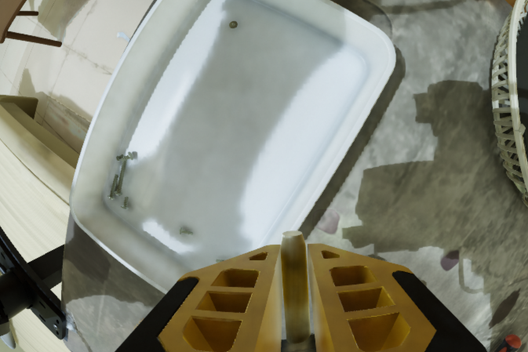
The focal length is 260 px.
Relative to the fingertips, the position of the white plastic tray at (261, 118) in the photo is higher.
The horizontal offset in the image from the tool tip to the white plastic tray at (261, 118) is 2.2 centimetres to the left.
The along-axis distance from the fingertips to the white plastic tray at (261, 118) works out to 12.0 centimetres.
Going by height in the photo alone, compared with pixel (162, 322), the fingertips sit higher.
